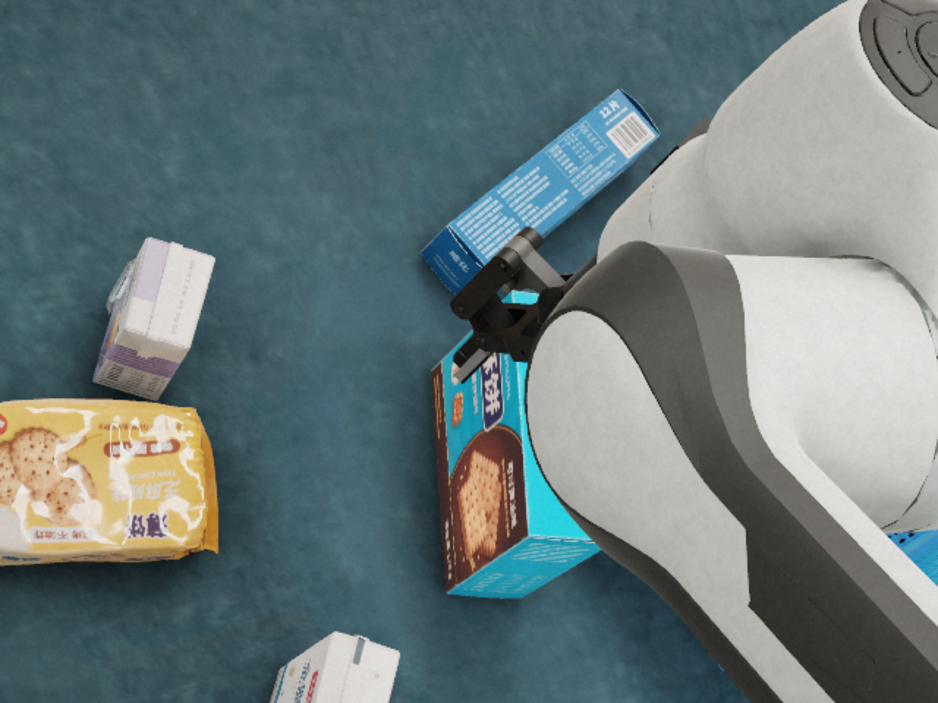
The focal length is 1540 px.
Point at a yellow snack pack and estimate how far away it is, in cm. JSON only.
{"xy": [37, 448], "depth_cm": 86.9}
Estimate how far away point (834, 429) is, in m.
0.470
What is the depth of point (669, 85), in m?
1.267
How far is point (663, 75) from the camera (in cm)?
126.8
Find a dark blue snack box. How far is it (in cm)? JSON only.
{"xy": [500, 214], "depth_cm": 107.9}
